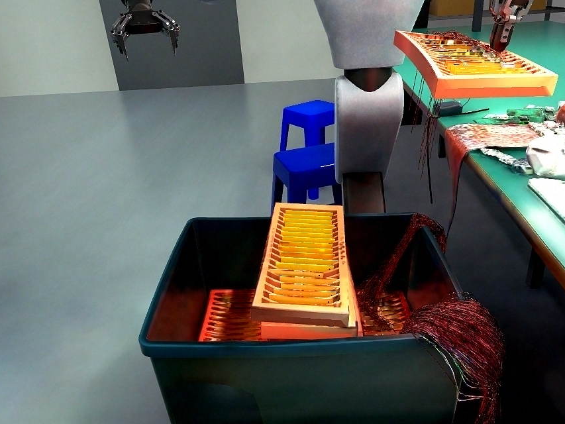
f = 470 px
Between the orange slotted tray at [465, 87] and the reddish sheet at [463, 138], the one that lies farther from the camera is the reddish sheet.
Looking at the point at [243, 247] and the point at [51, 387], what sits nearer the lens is the point at [243, 247].
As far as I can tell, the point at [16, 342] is 170 cm from the camera.
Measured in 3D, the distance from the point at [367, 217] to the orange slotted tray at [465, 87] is 49 cm.
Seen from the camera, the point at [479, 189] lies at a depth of 257 cm.
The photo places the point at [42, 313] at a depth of 185 cm.
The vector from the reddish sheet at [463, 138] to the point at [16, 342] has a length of 164 cm.
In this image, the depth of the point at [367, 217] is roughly 105 cm.
